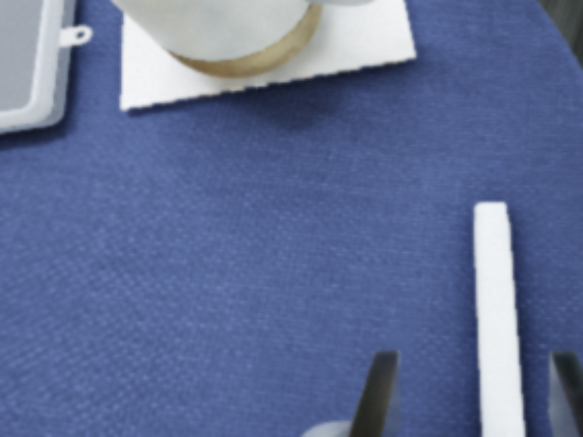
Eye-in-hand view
At what distance from the camera does the white marker at (499, 266) appear?
A. 101 mm
B. 393 mm
C. 52 mm
D. 200 mm
-> D
Compute the depth of pixel (505, 353) in camera coordinates.
A. 192 mm
B. 93 mm
-> A
How far away does pixel (386, 42) sit from the point where this was shot?
A. 383 mm
B. 250 mm
C. 584 mm
D. 164 mm
-> B
From the camera, how far is pixel (456, 58)?
A. 62 mm
B. 242 mm
C. 122 mm
-> B
Camera distance of pixel (328, 248)?
A. 508 mm
B. 56 mm
C. 117 mm
D. 244 mm
-> D
Let me check the distance from the white marker at (499, 266) to pixel (408, 46).
A. 235 mm
B. 434 mm
C. 127 mm
D. 69 mm
-> C
Any idea how far pixel (456, 58) is from pixel (351, 384)?
A. 169 mm
B. 247 mm
-> A
